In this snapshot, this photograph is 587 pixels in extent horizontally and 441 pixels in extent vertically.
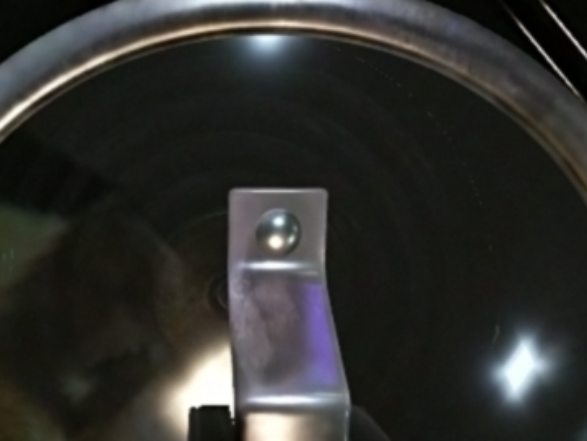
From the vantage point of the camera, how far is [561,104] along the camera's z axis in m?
0.136

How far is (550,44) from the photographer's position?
8.77 inches

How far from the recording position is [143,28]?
0.120 metres

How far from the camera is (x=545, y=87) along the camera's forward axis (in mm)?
134

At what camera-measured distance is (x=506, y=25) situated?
0.223 meters

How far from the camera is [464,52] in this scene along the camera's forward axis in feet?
0.426

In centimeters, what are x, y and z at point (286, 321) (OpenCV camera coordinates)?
(-0.1, 1.7, 11.2)

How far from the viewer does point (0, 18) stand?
0.202 meters

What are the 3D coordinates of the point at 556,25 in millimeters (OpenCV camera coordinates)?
(80, -60, 219)

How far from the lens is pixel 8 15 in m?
0.202

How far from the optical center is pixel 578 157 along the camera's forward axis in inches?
5.41

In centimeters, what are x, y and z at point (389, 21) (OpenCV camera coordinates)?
(1.7, -3.7, 12.6)
